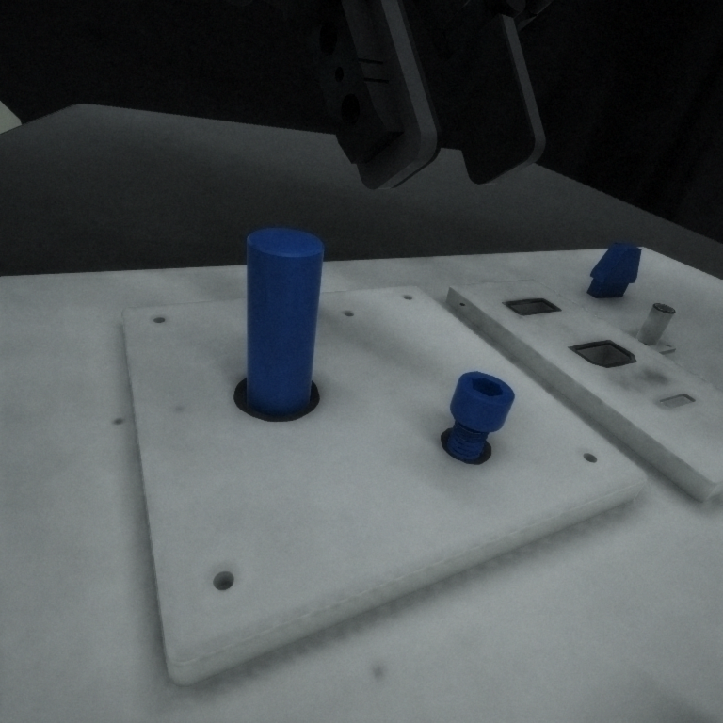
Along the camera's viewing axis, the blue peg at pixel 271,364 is 10.5 centimeters out.
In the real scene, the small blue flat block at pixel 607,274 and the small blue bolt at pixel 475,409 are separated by 16.6 centimeters, point to point.
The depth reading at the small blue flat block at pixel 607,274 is 22.5 centimeters.
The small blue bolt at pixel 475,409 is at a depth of 9.9 centimeters.
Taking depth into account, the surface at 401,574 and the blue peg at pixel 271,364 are 5.1 centimeters apart.
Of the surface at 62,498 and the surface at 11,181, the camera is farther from the surface at 11,181.
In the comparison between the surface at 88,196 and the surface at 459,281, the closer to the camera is the surface at 459,281.
